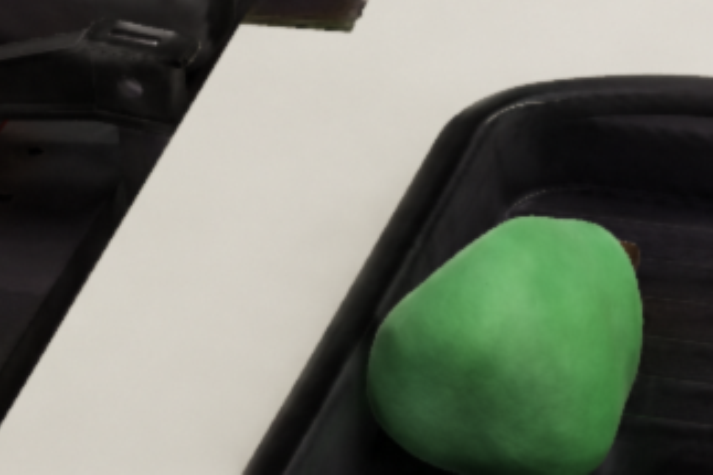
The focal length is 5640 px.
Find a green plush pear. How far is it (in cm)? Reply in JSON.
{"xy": [497, 345], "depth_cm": 142.7}
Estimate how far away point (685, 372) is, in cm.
150.0
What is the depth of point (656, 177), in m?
1.571
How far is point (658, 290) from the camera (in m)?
1.534
